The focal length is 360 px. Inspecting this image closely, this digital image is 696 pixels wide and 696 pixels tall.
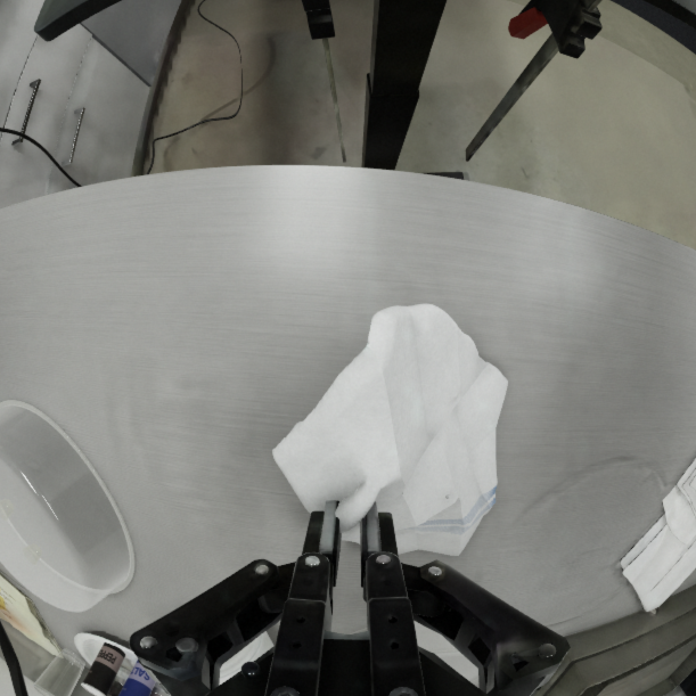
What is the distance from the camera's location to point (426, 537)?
24.3 centimetres

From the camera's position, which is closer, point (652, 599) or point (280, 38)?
point (652, 599)

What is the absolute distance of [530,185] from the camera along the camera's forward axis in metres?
1.056

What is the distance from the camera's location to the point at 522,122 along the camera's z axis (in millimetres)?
1016

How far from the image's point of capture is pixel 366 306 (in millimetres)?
231

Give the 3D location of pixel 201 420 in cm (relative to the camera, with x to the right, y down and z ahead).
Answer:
(-11.0, 5.4, 24.7)

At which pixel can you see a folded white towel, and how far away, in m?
[651,558], 0.262 m

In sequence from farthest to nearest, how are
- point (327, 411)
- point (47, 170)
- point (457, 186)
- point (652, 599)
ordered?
1. point (47, 170)
2. point (652, 599)
3. point (457, 186)
4. point (327, 411)

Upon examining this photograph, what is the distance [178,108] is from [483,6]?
1.322m

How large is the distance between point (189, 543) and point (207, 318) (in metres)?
0.207

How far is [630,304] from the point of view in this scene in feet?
0.738

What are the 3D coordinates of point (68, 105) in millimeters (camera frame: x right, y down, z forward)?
(-739, -648, 575)

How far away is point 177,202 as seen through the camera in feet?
0.726

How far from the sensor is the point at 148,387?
24.4 cm

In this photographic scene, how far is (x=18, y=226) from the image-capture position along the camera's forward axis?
22.3 cm

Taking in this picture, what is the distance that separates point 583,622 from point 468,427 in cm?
37.7

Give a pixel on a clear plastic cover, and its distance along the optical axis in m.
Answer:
(66,543), 0.205 m

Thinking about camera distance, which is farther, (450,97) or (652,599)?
(450,97)

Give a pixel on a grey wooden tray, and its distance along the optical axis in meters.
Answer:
(595, 676), 0.214 meters

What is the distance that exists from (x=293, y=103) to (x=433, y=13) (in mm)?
965
